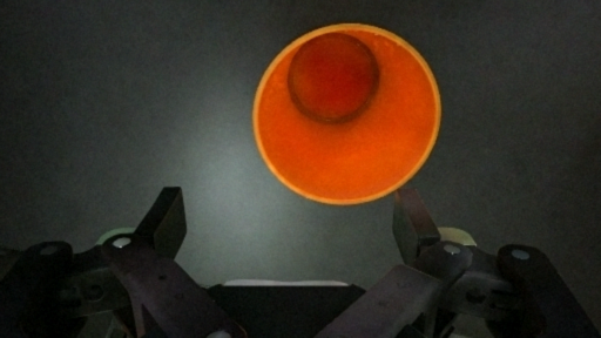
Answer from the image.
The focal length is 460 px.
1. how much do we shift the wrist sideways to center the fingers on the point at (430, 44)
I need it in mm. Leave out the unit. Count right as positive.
78
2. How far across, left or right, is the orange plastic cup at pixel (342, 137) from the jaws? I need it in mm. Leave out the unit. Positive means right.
27
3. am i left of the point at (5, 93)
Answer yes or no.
No
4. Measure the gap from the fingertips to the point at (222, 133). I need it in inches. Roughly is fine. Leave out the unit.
4
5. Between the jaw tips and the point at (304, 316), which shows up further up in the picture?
The jaw tips
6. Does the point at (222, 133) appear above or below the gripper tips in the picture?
Above
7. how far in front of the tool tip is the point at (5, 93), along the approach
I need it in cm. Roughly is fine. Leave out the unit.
9
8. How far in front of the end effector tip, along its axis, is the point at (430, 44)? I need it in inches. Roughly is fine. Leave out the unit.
4
